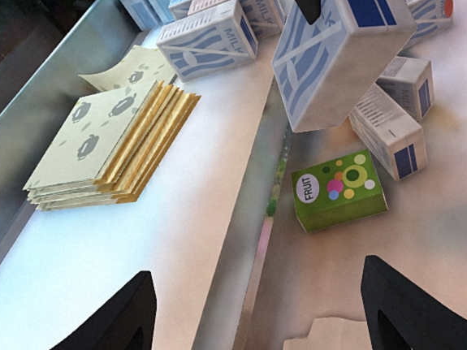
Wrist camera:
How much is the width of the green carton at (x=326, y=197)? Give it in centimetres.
9.1 cm

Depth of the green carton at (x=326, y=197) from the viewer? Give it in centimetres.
40.8 cm

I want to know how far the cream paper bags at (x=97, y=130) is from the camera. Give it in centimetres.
44.3 cm

